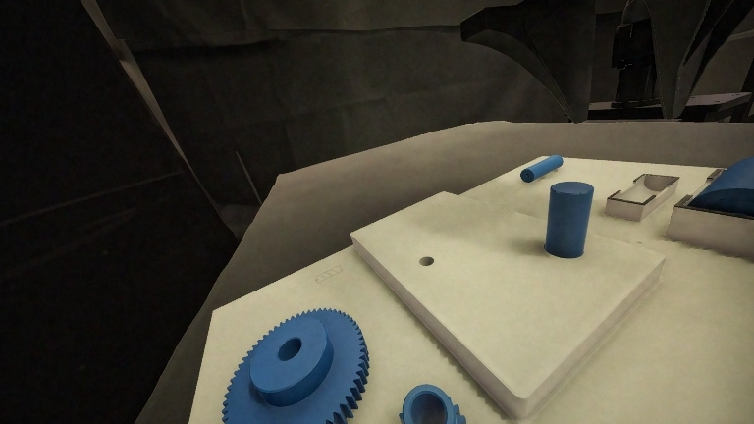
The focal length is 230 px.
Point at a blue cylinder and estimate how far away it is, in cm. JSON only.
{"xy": [566, 237], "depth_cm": 11.5}
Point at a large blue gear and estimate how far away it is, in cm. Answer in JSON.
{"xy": [317, 390], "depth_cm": 9.3}
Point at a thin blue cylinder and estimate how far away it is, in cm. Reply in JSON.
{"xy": [544, 164], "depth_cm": 23.9}
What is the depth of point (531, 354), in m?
0.083
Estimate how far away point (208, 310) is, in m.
0.174
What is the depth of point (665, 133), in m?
0.293
